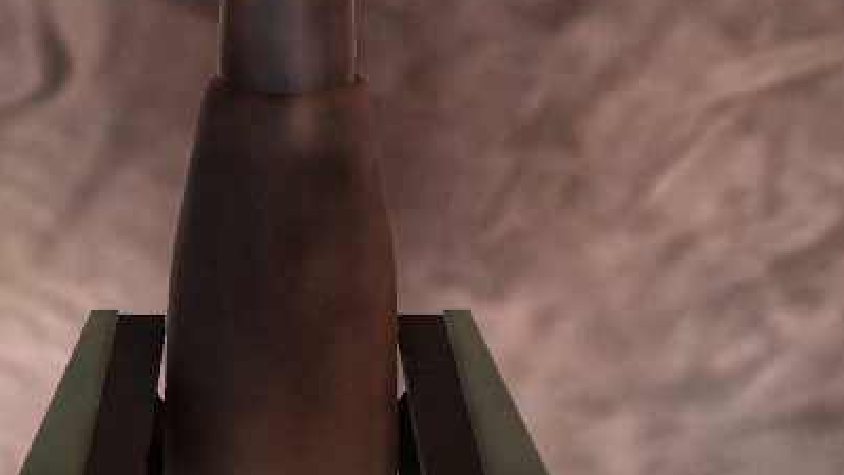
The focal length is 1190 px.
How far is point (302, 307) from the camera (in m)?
0.161
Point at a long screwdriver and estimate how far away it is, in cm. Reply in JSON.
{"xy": [283, 465], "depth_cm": 16.8}
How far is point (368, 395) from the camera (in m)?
0.170
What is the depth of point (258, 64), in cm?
15.7
